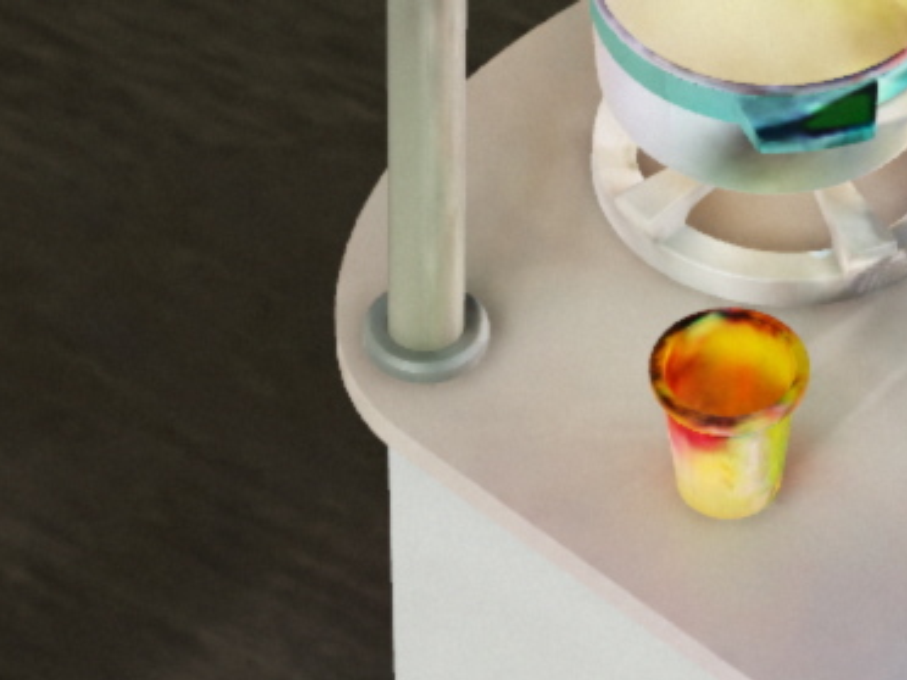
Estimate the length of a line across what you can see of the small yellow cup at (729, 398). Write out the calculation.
Actual span ≈ 7.0 cm
Edge pixels: (729, 307), (729, 519)
Span in the image = 519 - 307 = 212 px
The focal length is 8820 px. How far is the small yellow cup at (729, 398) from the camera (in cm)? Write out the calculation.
Distance from the camera = focal length · actual span / span in the image = 8820 · 7.0 / 212 = 291.2 cm
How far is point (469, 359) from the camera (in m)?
2.923
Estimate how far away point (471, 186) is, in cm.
298.2
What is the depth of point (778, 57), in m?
2.983
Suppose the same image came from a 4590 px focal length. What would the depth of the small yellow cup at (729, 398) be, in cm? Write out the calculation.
Distance from the camera = focal length · actual span / span in the image = 4590 · 7.0 / 212 = 151.6 cm
